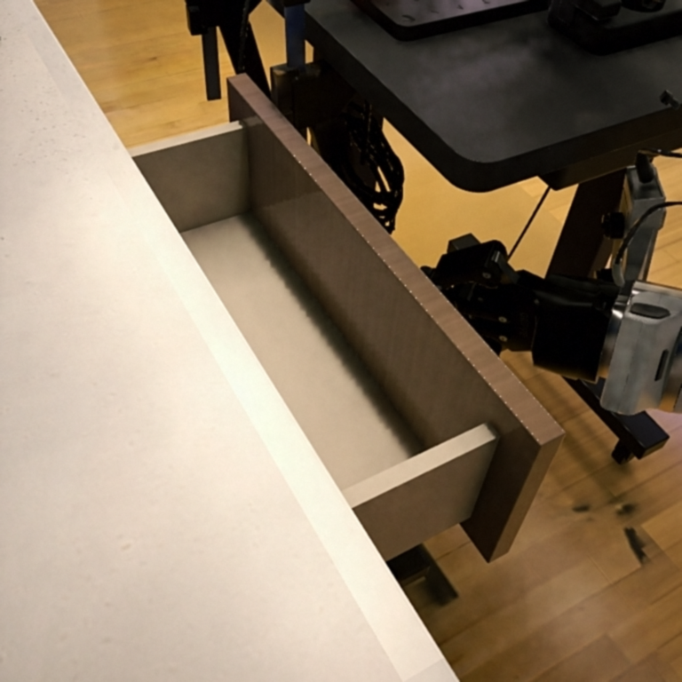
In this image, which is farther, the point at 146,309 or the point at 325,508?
the point at 146,309

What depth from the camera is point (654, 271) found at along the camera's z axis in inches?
68.17

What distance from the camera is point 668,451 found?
4.595 feet

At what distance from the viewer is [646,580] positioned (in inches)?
48.42

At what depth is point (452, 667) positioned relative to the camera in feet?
3.685

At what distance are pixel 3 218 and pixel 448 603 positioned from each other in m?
0.958

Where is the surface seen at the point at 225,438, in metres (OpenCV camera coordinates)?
(-0.056, 0.047, 0.359)

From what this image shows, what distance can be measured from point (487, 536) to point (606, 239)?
0.836 meters

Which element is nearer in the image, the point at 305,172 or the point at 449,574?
the point at 305,172

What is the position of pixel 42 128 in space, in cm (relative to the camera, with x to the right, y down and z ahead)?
(-20.8, -14.8, 52.0)

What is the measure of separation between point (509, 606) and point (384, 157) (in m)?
0.807

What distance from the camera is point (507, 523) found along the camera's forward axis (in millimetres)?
486

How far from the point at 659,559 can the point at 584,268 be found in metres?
0.505

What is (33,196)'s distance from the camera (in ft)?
1.545

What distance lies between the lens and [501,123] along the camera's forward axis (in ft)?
1.692

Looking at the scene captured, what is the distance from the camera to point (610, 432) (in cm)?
142.4

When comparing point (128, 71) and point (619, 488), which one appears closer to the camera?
point (619, 488)

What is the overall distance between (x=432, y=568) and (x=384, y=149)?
2.513ft

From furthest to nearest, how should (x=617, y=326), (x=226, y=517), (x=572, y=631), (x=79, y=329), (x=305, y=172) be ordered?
1. (x=572, y=631)
2. (x=305, y=172)
3. (x=617, y=326)
4. (x=79, y=329)
5. (x=226, y=517)

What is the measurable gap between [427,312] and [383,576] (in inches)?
8.10

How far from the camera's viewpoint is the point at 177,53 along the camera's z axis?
7.485ft

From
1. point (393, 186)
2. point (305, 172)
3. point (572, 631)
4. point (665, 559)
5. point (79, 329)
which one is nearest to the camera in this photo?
point (79, 329)

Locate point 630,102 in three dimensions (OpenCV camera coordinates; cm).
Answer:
(21.0, -17.3, 54.4)
